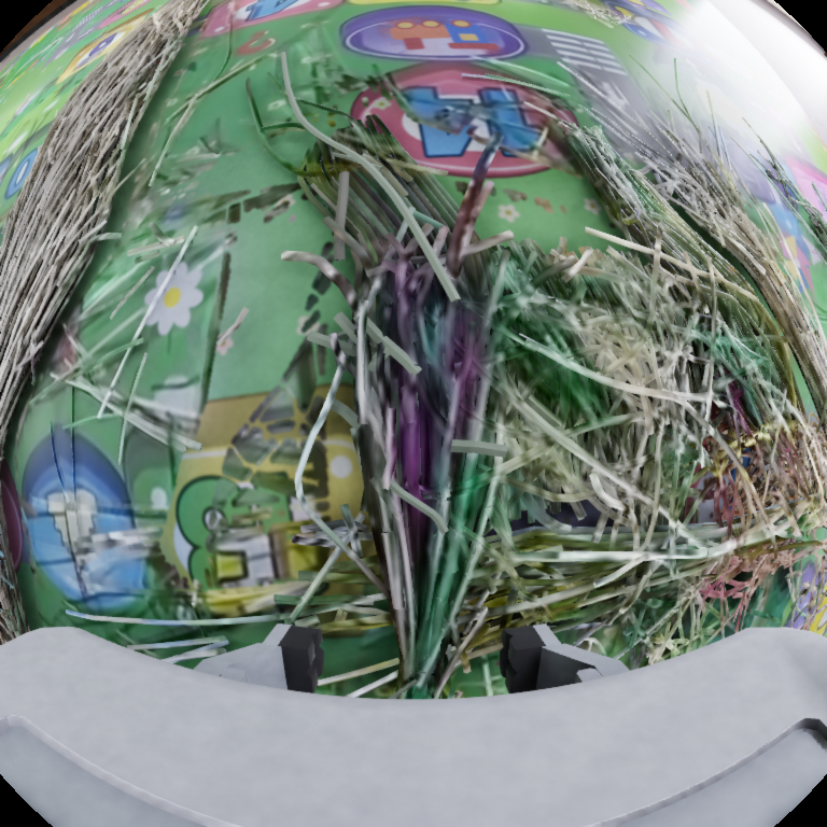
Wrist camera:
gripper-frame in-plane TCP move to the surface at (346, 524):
29mm to the left, 32mm up
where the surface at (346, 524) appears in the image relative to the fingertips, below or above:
above
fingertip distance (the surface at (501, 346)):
119mm
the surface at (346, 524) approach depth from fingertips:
48mm
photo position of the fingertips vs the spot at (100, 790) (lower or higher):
higher
